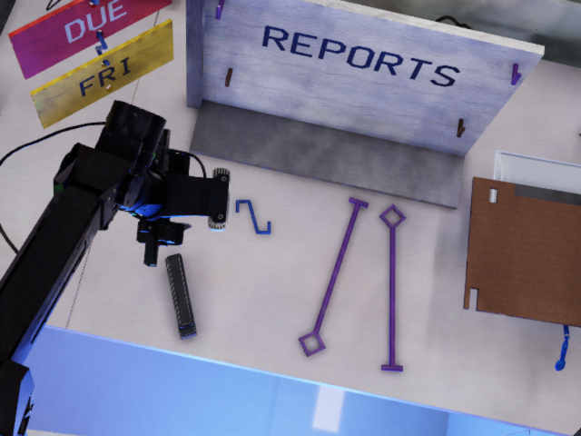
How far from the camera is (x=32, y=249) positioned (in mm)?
854

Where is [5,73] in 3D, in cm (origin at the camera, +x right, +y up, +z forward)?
(-42.6, 21.7, 135.2)

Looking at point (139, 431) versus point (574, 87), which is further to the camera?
point (139, 431)

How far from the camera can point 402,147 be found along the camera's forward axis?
54.01 inches

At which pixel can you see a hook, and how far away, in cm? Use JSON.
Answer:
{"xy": [265, 232], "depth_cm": 131.3}

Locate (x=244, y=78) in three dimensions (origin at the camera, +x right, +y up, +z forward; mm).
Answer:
(-65, 196, 1272)

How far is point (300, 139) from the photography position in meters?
1.358

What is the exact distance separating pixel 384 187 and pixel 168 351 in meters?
0.398

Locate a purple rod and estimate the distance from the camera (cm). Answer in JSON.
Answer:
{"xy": [351, 224], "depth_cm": 132.7}

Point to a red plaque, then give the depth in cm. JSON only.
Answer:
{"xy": [74, 34], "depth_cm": 99.0}

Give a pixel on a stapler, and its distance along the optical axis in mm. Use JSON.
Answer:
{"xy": [178, 280], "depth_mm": 1246}

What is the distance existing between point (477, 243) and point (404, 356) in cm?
19.5

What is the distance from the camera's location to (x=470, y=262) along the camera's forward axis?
1.216m

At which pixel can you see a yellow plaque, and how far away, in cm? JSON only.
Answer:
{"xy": [152, 41], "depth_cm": 111.3}

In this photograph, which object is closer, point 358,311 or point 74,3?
point 74,3

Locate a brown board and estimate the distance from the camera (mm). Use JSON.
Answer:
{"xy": [512, 254], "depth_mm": 1225}

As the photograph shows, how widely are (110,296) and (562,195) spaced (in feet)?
2.127

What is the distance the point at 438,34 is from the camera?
1.073m

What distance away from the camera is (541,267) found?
1.223 meters

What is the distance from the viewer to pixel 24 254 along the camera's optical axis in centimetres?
86.1

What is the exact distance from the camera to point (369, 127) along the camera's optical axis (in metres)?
1.346

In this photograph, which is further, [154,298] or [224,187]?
[154,298]

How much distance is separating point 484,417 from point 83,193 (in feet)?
2.226
